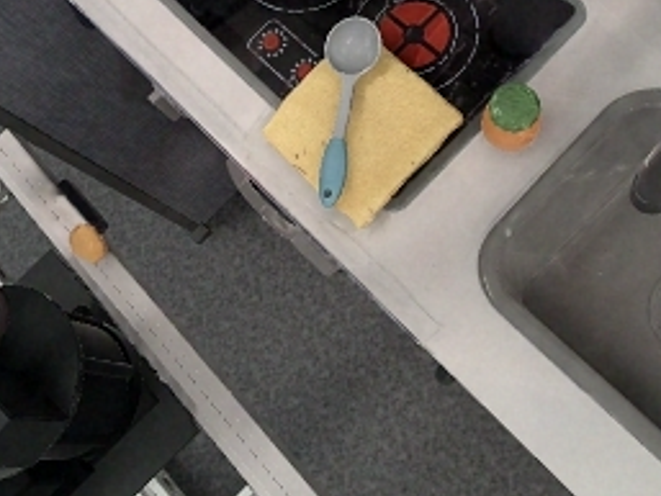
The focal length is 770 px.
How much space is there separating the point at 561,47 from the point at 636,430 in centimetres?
24.7

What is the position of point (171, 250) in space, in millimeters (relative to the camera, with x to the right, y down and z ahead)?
(-252, 1, 1250)

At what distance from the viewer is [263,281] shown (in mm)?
1202

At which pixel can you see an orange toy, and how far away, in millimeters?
(518, 116), 453 millimeters

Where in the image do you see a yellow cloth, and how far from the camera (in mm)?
[381, 116], 505 mm

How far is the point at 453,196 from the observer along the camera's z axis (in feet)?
1.639

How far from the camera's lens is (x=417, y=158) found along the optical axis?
1.613ft

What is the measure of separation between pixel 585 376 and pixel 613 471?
5.4cm

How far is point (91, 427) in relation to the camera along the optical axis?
472mm

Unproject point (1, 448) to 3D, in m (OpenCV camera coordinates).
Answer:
(-0.157, 0.094, 0.388)

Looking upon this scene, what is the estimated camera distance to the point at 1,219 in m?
1.338

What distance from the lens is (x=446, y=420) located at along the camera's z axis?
1.094 metres

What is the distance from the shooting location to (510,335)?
47.3cm

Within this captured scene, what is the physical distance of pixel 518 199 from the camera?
0.489 m
